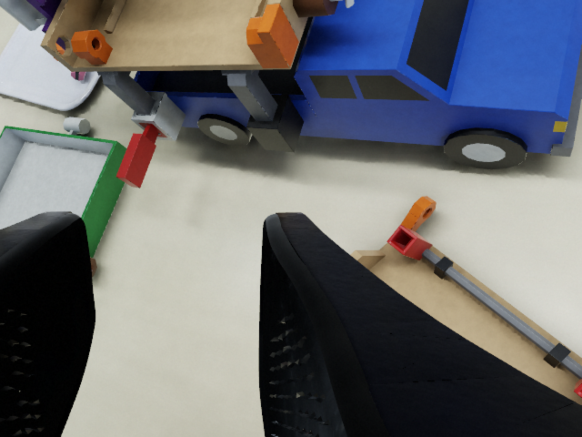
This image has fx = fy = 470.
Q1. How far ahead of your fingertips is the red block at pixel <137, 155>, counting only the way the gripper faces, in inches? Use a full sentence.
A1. The approach depth from the fingertips to the red block at pixel <137, 155> is about 10 in.

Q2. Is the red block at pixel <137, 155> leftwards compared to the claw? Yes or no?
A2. yes

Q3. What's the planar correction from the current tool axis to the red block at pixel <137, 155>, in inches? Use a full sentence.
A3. It's 2 in left and 3 in down in the gripper's frame.

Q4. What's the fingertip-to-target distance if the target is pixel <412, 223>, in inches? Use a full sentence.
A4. Measured at the fingertips, my distance to pixel <412, 223> is 9 in.

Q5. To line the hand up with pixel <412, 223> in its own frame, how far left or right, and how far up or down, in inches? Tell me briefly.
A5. You'd move 5 in right and 3 in down.

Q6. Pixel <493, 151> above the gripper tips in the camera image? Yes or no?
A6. Yes.

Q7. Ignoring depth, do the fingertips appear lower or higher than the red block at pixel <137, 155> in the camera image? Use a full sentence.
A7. The fingertips are lower in the camera image.

